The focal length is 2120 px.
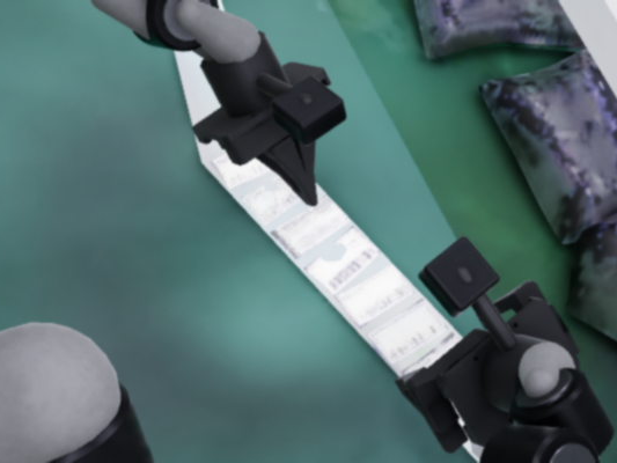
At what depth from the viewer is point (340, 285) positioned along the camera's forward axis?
5.619 ft

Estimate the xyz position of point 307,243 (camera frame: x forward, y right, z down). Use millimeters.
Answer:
(1731, -1, 10)

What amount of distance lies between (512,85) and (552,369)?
423 millimetres

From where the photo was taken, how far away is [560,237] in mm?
1750

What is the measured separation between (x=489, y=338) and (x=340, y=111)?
20.6cm

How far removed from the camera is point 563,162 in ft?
5.77

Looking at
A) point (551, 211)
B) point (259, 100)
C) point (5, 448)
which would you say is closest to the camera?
point (5, 448)

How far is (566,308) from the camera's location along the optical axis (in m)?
1.72

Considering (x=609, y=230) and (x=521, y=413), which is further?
(x=609, y=230)

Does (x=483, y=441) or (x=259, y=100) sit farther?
(x=259, y=100)

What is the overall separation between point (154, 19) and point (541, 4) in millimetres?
395

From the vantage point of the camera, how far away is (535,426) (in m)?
1.41

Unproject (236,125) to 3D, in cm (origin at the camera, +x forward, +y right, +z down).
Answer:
(164.5, -5.6, -8.2)

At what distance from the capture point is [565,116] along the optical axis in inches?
69.87

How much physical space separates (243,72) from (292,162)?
84mm

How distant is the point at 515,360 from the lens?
1.50m

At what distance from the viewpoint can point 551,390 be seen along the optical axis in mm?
1431
